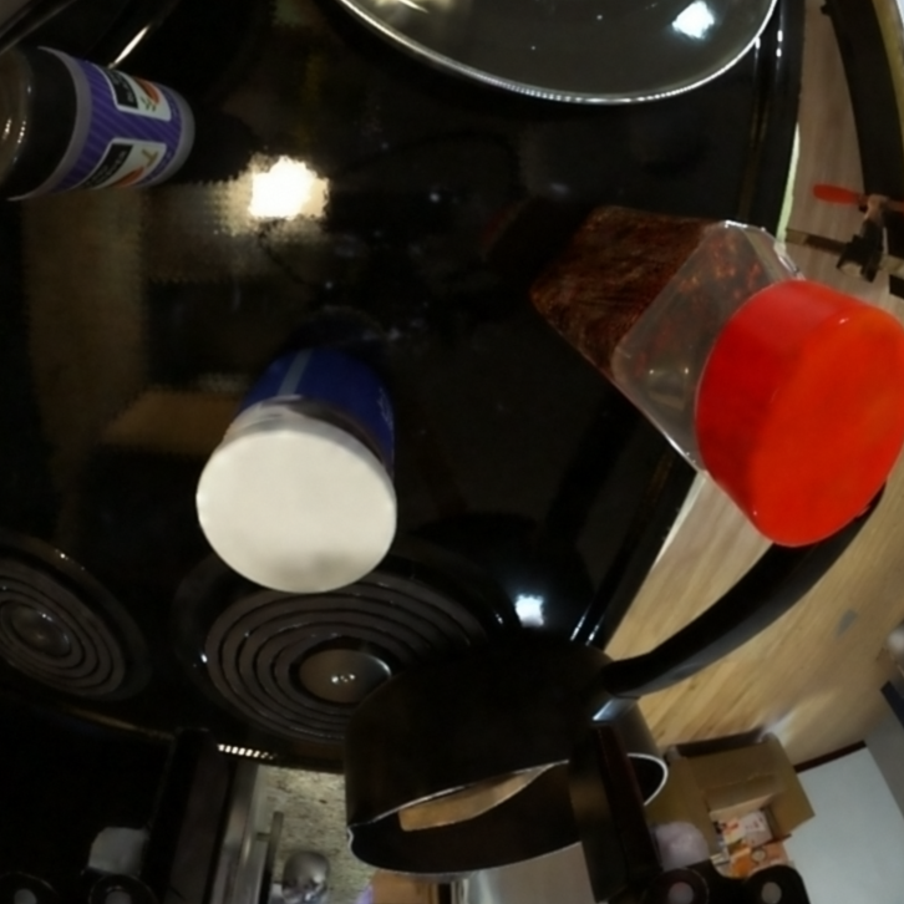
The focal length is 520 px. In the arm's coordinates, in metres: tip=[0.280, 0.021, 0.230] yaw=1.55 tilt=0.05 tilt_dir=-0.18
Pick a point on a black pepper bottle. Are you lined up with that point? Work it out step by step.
Black pepper bottle: at (111, 105)
Going straight down, the gripper lands at: (393, 435)
Gap right in the image: about -0.083 m
Gap up in the image: about 0.143 m
Image right, in the arm's axes = (cos(yaw), sin(yaw)) = (cos(1.55), sin(1.55)) = (0.021, 1.000)
Image up, in the arm's axes = (-sin(yaw), cos(yaw)) = (-1.000, 0.021)
Move = gap right * image right + gap up * image up = -0.083 * (0.021, 1.000) + 0.143 * (-1.000, 0.021) = (-0.145, -0.080) m
Target = tip + move = (0.280, 0.021) + (-0.145, -0.080) = (0.135, -0.059) m
Length of the move = sqrt((-0.145)^2 + (-0.080)^2) = 0.166 m
Lined up (within 0.02 m)? 0.166 >= 0.02, so no
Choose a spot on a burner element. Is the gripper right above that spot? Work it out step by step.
Burner element: at (29, 595)
Going straight down, the gripper lands at: (393, 435)
Gap right in the image: about -0.255 m
Gap up in the image: about -0.122 m
Image right, in the arm's axes = (cos(yaw), sin(yaw)) = (cos(1.55), sin(1.55)) = (0.021, 1.000)
Image up, in the arm's axes = (-sin(yaw), cos(yaw)) = (-1.000, 0.021)
Move = gap right * image right + gap up * image up = -0.255 * (0.021, 1.000) + (-0.122) * (-1.000, 0.021) = (0.117, -0.258) m
Target = tip + move = (0.280, 0.021) + (0.117, -0.258) = (0.397, -0.237) m
Length of the move = sqrt(0.117^2 + (-0.258)^2) = 0.283 m
Lined up (within 0.02 m)? 0.283 >= 0.02, so no
